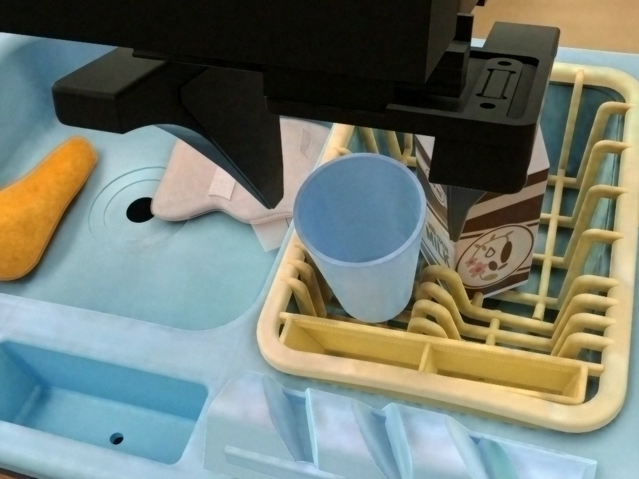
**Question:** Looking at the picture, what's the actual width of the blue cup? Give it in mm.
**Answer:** 46 millimetres

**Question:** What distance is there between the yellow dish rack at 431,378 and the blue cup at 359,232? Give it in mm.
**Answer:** 81 millimetres

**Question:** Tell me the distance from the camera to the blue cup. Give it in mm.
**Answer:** 326 millimetres

